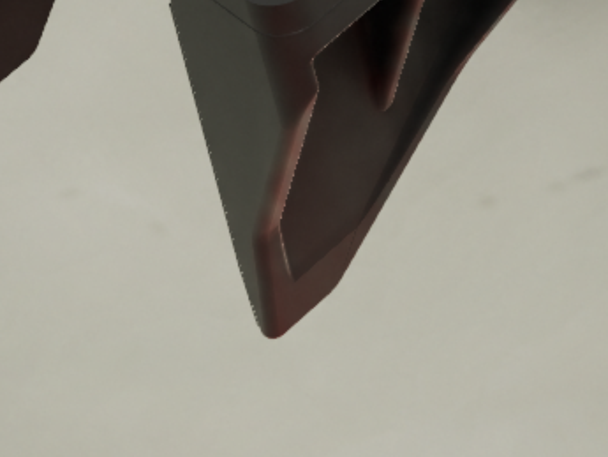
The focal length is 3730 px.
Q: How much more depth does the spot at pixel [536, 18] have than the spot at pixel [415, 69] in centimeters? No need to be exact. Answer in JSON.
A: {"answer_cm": 51}
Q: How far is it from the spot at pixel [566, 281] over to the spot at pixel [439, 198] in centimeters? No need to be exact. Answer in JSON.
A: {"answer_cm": 4}
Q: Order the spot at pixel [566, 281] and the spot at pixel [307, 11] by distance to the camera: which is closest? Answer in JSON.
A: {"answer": "spot at pixel [307, 11]"}
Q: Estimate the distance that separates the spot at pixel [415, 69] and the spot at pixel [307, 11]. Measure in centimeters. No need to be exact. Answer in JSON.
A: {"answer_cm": 6}
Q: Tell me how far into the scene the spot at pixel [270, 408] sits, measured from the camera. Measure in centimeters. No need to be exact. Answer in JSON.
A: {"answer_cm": 87}
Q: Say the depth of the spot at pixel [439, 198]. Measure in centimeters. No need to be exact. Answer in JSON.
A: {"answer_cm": 92}
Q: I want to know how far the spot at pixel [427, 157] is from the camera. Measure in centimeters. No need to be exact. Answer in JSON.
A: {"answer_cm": 93}
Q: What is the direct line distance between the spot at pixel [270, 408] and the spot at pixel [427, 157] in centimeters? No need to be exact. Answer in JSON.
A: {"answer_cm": 9}
